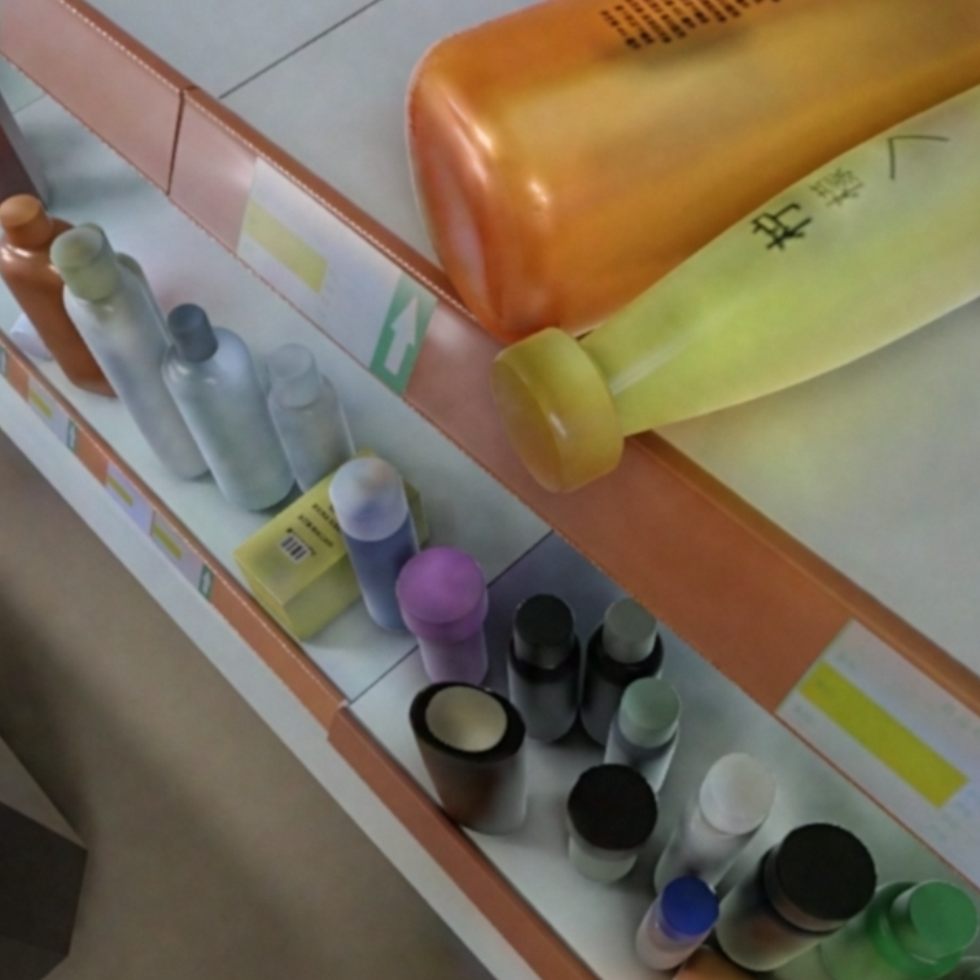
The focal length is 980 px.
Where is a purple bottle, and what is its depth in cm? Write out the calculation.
Pixel: (459, 597)
Opposite edges: (403, 616), (485, 616)
Apparent size = 485 - 403 = 82 px
Actual size ≈ 6.1 cm
Depth = focal length · actual size / apparent size = 980 · 6.1 / 82 = 72.9 cm
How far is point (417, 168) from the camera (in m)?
0.284
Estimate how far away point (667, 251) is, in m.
0.272
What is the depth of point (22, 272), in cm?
85.0
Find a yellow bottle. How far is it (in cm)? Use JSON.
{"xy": [903, 227], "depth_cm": 23.9}
